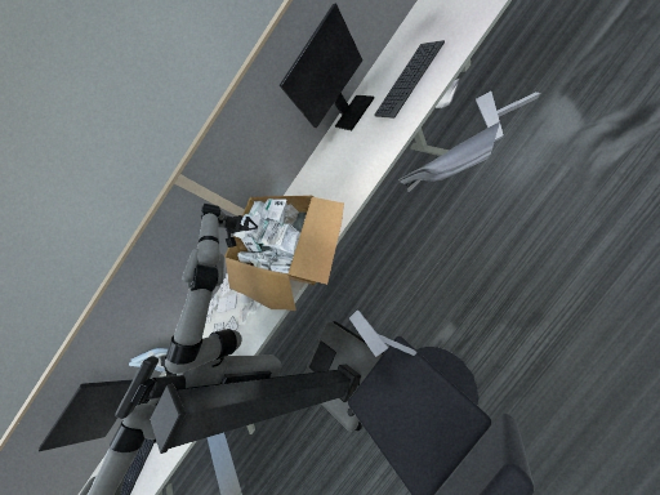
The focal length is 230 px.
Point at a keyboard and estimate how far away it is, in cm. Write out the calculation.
Pixel: (395, 96)
Endpoints: (383, 117), (434, 41)
Apparent size = sqrt((434 - 383)^2 + (117 - 41)^2) = 92 px
Physical size: about 44.2 cm
Distance from the camera = focal length * physical size / apparent size = 230 * 44.2 / 92 = 110.5 cm
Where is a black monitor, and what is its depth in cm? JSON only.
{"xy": [80, 413], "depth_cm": 125.0}
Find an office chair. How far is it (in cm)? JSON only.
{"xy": [438, 398], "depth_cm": 94.5}
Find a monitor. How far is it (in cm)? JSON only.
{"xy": [311, 72], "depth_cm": 111.7}
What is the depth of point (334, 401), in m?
1.424
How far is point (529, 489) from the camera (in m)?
0.426
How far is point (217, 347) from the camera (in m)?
0.797
